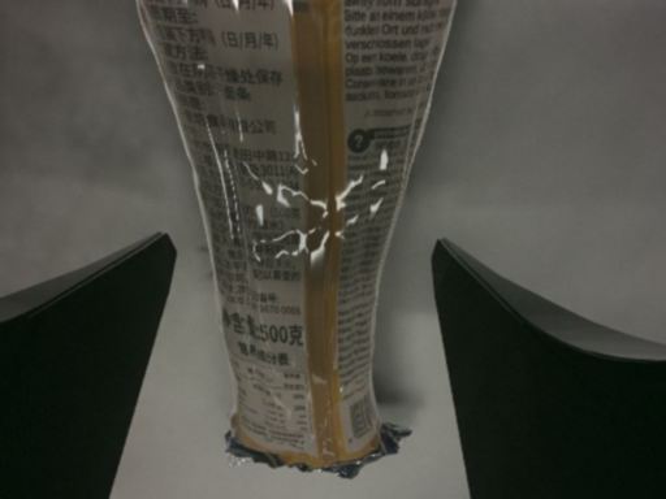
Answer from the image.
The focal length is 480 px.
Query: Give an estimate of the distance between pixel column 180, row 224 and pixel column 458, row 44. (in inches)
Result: Approximately 4.2 in.
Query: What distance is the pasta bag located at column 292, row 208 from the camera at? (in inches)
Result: It's about 4.9 in away.
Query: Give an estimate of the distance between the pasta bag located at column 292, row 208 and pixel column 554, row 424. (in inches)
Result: approx 3.0 in
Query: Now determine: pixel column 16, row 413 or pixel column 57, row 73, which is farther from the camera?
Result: That would be pixel column 57, row 73.
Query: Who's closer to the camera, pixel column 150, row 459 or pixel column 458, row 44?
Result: Pixel column 458, row 44 is nearer.
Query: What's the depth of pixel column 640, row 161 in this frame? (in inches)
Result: It's 6.0 in away.
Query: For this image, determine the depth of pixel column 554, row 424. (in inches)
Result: About 2.9 in from the camera.
